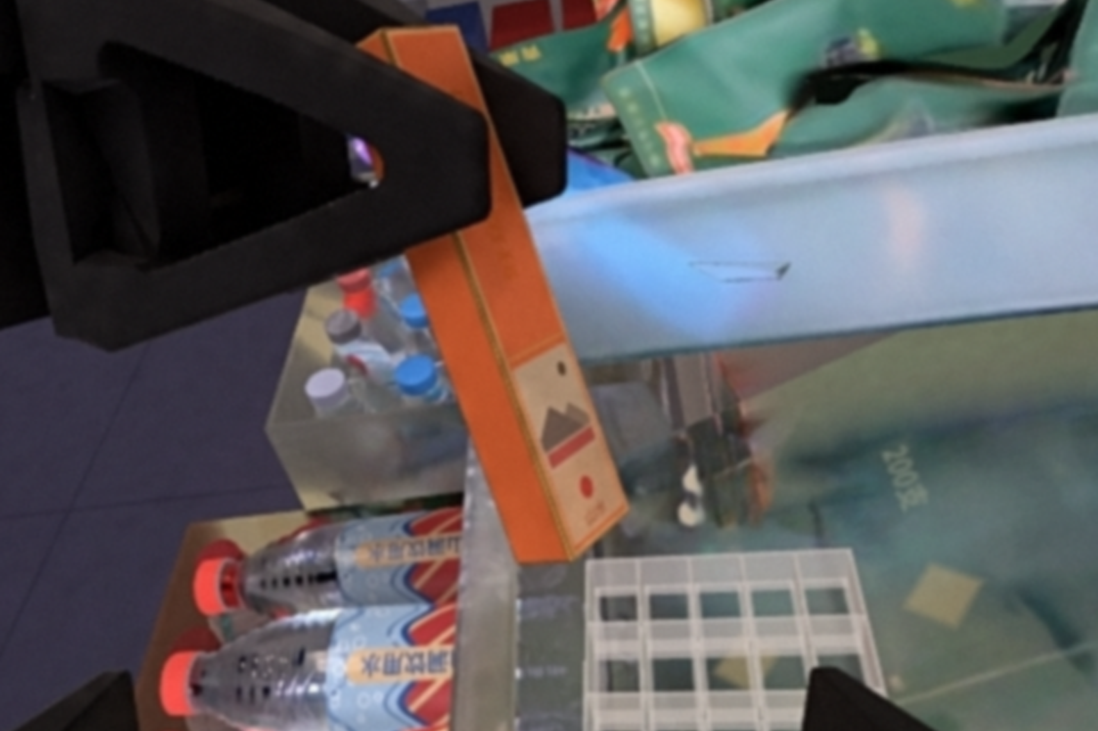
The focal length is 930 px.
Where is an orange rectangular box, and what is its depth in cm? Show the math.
Position in the image: (509, 345)
Endpoints: (425, 313), (544, 271)
Apparent span = √((544 − 425)² + (313 − 271)²) = 126 px
Physical span ≈ 2.0 cm
Distance from the camera = focal length × physical span ÷ apparent span = 930 × 2.0 ÷ 126 = 14.8 cm
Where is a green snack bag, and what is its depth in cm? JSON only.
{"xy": [743, 74], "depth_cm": 27.4}
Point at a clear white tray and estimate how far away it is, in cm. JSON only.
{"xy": [773, 572], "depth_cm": 25.4}
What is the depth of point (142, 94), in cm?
14.7
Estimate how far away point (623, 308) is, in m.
0.320
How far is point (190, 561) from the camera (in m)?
0.617
